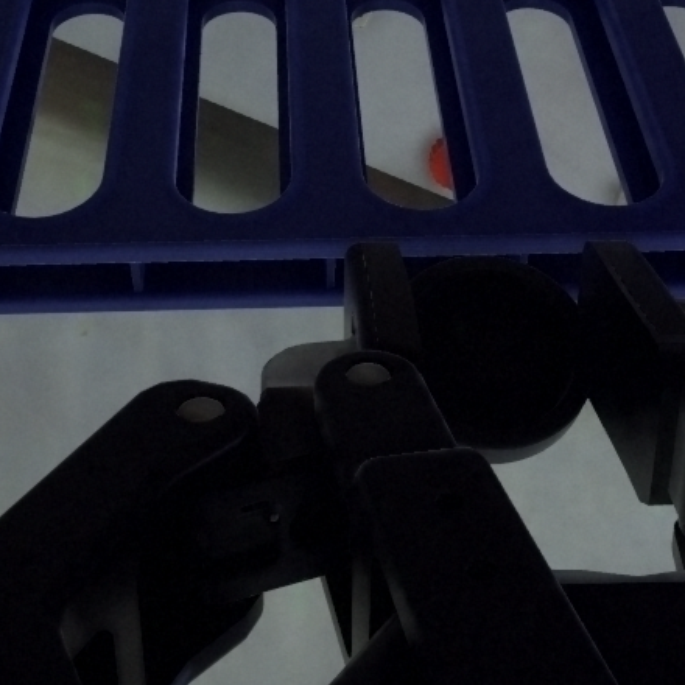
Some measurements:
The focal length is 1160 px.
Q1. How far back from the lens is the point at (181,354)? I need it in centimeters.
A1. About 46.2 cm.

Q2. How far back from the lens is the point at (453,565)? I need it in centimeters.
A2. About 9.1 cm.

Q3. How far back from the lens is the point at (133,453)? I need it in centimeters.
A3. About 11.3 cm.

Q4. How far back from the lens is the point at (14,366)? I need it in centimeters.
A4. About 41.2 cm.

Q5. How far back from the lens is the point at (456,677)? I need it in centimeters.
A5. About 8.1 cm.

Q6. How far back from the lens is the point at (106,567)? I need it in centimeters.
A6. About 10.1 cm.

